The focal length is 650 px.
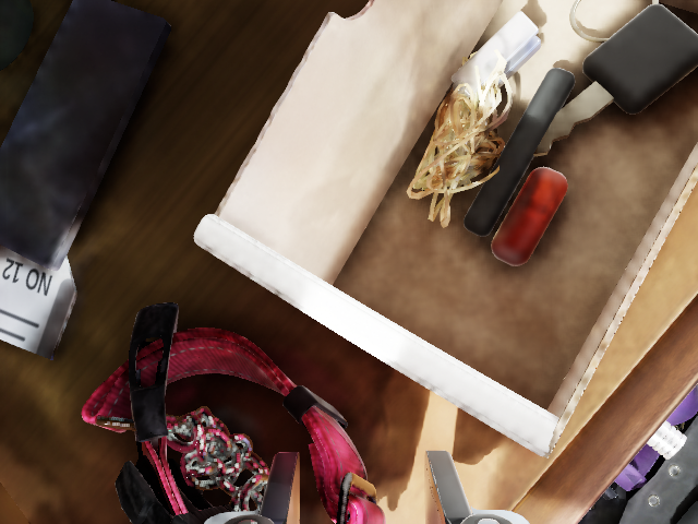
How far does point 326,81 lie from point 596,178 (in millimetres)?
92

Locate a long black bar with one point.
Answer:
[513,174]

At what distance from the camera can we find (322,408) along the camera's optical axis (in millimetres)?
182

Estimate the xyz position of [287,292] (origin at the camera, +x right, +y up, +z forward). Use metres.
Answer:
(-0.012, -0.006, 0.127)

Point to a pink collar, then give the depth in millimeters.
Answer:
(340, 481), 170 millimeters

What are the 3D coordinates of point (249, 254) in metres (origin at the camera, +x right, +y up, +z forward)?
(-0.020, 0.001, 0.131)

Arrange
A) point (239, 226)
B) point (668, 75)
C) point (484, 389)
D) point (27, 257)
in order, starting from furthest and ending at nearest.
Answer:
point (27, 257)
point (668, 75)
point (239, 226)
point (484, 389)

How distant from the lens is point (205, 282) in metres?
0.229

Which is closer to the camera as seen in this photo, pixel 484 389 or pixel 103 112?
pixel 484 389

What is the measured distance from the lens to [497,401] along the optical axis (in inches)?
4.43

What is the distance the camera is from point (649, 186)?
0.628ft

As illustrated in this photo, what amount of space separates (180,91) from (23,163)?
68 millimetres

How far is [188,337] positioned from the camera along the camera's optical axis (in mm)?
201

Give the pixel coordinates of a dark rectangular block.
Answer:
[39, 197]

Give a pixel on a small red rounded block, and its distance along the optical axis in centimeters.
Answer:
(549,193), 18.9 centimeters

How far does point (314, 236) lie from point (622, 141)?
0.097 m

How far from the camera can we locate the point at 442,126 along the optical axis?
0.201 metres

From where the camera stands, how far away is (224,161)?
238mm

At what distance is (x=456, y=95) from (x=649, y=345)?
0.306ft

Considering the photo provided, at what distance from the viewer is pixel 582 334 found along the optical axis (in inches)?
7.38

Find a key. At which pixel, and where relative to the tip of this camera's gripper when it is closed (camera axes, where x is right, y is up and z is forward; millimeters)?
(644, 39), offset (84, 126, 18)
